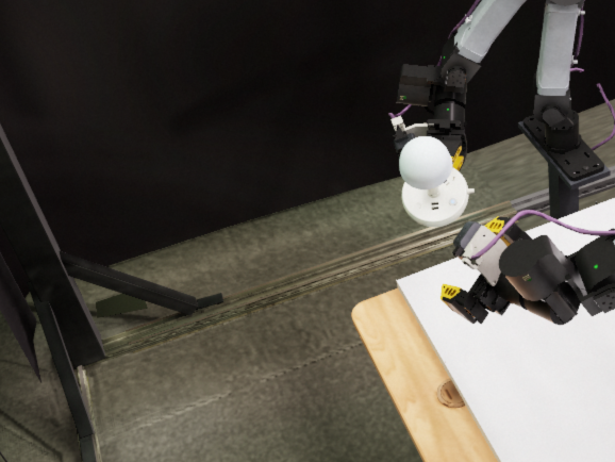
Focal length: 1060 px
**Question:** What's the depth to the spot at (75, 84)?
Options: 2.5 meters | 5.3 meters
**Answer:** 2.5 meters

**Question:** Would you say the white desk lamp at pixel (431, 205) is behind the spot at (303, 417), depth-wise, from the camera's view?
Options: No | Yes
**Answer:** No

**Question:** What's the depth of the spot at (536, 397) in this frame?
Options: 2.6 meters | 1.6 meters
**Answer:** 1.6 meters

**Question:** is the spot at (48, 282) more distant from the lens than the spot at (534, 394)
Options: No | Yes
**Answer:** Yes

**Question:** Compare the depth of the spot at (101, 17) and the spot at (538, 109); which is closer to the camera?
Options: the spot at (538, 109) | the spot at (101, 17)
**Answer:** the spot at (538, 109)

**Question:** Can you measure the spot at (75, 84) to the spot at (303, 417)?
Options: 0.7 meters | 0.9 meters
**Answer:** 0.9 meters

